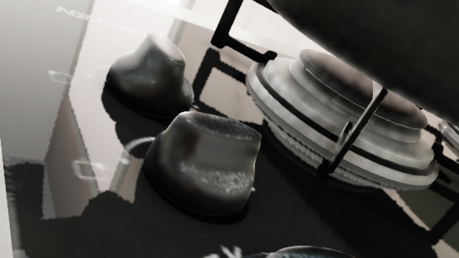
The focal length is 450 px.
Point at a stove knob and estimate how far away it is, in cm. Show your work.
Location: (225, 156)
Opposite edges: (150, 144), (253, 179)
Size in the image = sqrt((253 - 150)^2 + (179 - 144)^2) = 109 px
True size ≈ 3.6 cm
Depth = focal length * true size / size in the image = 450 * 3.6 / 109 = 14.9 cm
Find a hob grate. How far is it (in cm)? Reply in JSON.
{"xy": [229, 13], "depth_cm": 30.0}
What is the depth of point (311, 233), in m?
0.17
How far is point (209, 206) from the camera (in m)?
0.14
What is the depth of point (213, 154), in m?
0.14
